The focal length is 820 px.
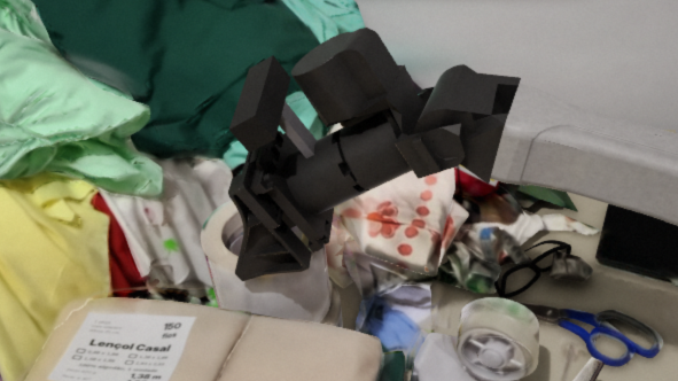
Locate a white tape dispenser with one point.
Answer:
(501,336)

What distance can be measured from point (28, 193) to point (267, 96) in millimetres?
257

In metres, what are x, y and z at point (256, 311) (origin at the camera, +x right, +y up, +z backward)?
(-0.080, -0.118, -0.801)

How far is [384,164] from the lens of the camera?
64.9cm

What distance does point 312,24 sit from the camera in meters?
1.052

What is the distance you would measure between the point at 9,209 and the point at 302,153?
26.1cm

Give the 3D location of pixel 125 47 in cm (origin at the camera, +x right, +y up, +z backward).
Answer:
(-24.3, 16.3, -94.5)

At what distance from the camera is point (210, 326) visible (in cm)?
75.1

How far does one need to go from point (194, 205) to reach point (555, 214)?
48.1 cm

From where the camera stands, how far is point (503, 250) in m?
1.012

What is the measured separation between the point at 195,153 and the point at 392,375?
0.341m

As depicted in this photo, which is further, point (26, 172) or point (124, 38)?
point (124, 38)

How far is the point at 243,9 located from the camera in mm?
987

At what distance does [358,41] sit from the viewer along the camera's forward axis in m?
0.614

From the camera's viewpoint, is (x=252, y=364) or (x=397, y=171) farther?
(x=252, y=364)

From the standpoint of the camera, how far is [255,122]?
61.4cm

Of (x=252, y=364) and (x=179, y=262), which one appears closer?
(x=252, y=364)

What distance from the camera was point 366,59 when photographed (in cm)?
60.7

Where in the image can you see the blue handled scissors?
(613, 333)
